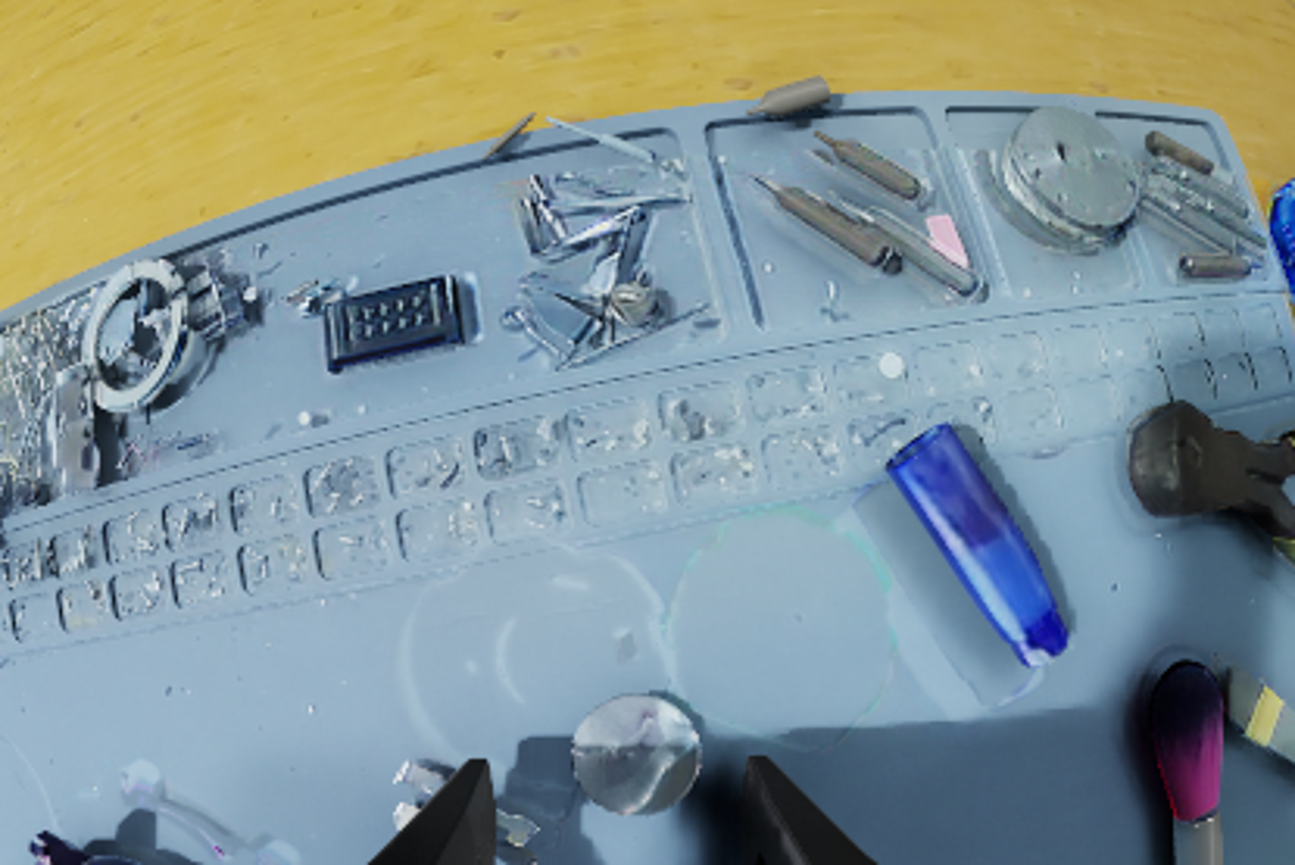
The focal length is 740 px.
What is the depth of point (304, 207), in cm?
11.5
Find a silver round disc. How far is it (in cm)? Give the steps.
Position in the image: (628, 769)
Edges: (571, 755), (698, 755)
Size in pixels = 698 - 571 = 127 px
Real size ~ 2.0 cm
Distance = focal length * real size / size in pixels = 740 * 2.0 / 127 = 11.7 cm
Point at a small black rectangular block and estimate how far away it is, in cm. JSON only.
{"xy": [357, 332], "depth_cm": 11.3}
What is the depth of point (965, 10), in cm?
12.3
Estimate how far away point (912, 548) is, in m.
0.12
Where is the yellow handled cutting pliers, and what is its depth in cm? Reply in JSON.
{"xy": [1165, 476], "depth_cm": 10.7}
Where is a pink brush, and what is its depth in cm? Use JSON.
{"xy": [1187, 710], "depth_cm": 10.3}
